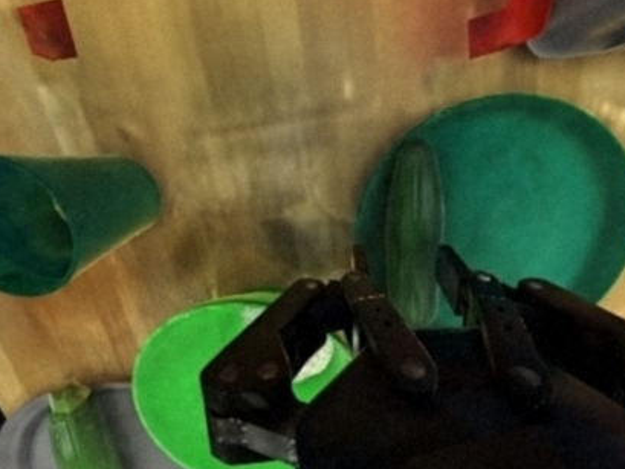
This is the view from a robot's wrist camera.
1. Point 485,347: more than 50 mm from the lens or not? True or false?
True.
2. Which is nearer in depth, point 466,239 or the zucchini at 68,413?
Should be point 466,239.
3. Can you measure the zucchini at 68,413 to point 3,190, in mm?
I'd say 195 mm.
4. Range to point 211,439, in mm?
Its depth is about 86 mm.
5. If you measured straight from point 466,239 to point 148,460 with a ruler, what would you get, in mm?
Roughly 391 mm.
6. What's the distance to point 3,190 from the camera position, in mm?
Around 193 mm.
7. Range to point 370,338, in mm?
Maybe 87 mm.
